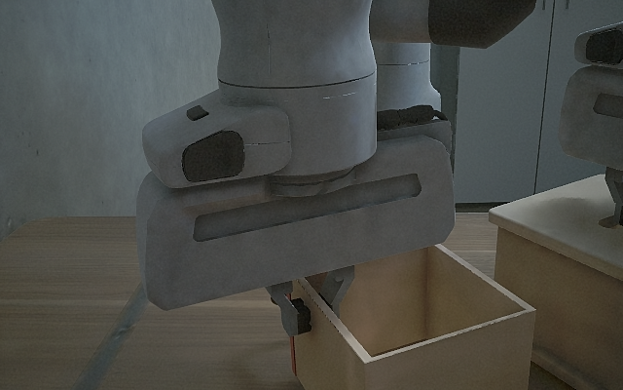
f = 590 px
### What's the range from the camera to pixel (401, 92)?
~94.3 cm

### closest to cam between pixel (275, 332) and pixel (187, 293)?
pixel (187, 293)

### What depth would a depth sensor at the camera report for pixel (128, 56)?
~113.8 cm

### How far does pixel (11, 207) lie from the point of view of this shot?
~75.6 cm

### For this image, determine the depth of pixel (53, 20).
~86.1 cm

